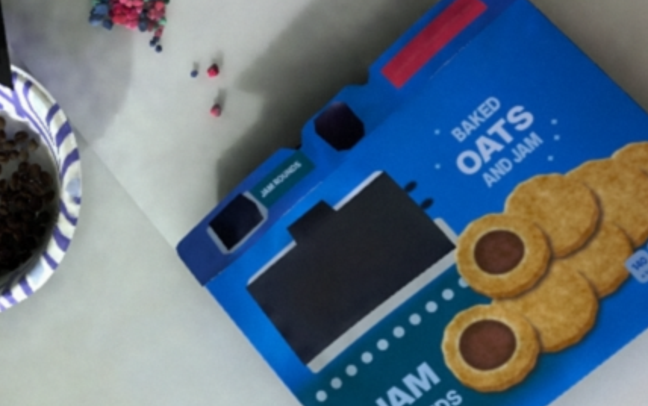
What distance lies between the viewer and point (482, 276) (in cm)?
43.4

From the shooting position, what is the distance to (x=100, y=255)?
1.657ft

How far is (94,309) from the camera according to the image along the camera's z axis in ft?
1.648

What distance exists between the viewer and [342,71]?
49.3 centimetres

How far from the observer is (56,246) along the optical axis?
0.472 metres

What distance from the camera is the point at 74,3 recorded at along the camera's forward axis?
20.49 inches

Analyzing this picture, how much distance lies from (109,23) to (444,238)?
0.728ft

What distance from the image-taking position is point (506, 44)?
1.458ft

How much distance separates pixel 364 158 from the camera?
0.447 meters

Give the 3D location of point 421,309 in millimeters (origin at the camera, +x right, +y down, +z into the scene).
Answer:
(43, 49, 436)

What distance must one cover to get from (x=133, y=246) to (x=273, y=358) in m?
0.112

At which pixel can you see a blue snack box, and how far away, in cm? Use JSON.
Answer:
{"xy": [359, 296], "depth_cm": 44.0}

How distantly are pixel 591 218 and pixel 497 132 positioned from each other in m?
0.055

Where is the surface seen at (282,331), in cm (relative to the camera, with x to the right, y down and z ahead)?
(-2.0, 6.1, 44.4)

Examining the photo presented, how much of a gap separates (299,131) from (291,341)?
0.379 feet
